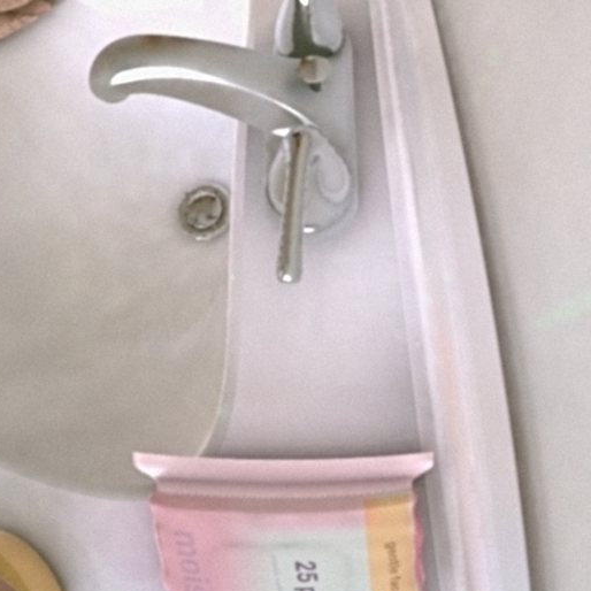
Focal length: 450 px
Depth to the faucet handle near [314, 35], please. No need to be exact. Depth: 22 cm.
Tell me the distance between the faucet handle near [314, 35] and the point at [138, 363]. No need to be exact. Somewhere around 25 cm.
The point at [199, 407] vs the point at [468, 309]: is the first one nearer the camera? (Y/N) N
What depth would a depth sensor at the camera report for the point at [281, 462]? No need to be exact. I'd say 19 cm.
Identify the one closer to the camera: the point at [288, 135] or the point at [138, 363]. The closer one is the point at [288, 135].
What's the camera's distance to the point at [10, 142]? No need to be exact. It's about 35 cm away.
Say the depth of the point at [475, 539]. No need to be exact. 15 cm from the camera.
Say how far the point at [199, 407] is from the point at [288, 135]. No need to be exact. The distance is about 19 cm.
